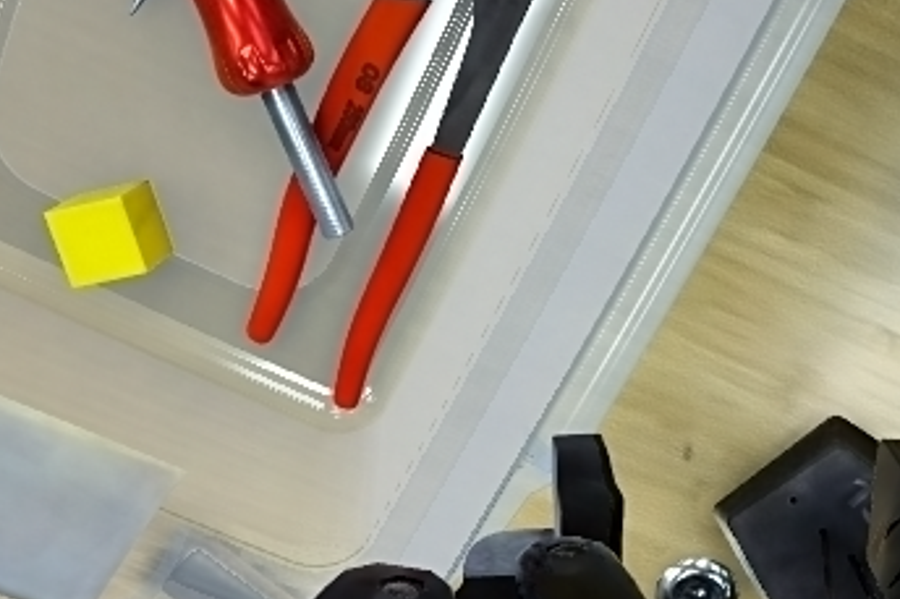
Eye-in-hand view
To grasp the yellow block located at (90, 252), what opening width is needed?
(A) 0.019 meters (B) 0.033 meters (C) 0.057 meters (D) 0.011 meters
(B)
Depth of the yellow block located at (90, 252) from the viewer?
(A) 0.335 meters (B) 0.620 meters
(A)
